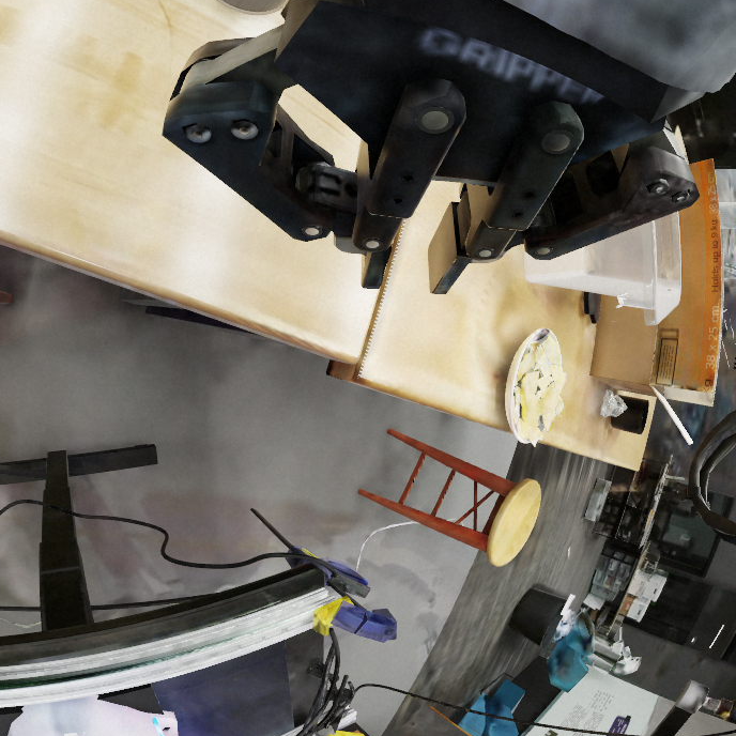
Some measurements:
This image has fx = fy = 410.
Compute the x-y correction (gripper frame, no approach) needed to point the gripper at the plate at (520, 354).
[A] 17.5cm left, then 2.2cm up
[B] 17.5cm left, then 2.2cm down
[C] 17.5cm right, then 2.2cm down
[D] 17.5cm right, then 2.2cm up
D
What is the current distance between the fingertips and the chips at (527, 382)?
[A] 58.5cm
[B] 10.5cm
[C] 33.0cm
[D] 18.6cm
C
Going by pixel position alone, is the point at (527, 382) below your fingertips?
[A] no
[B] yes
B
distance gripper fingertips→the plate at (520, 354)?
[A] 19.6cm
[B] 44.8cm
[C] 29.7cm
C
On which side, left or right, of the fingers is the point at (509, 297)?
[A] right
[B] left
A
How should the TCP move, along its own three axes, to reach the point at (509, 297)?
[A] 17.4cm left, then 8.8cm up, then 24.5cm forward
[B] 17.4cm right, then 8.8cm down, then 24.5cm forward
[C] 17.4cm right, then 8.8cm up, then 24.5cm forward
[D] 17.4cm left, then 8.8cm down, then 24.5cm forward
C
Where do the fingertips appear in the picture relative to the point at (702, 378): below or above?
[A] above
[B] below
A
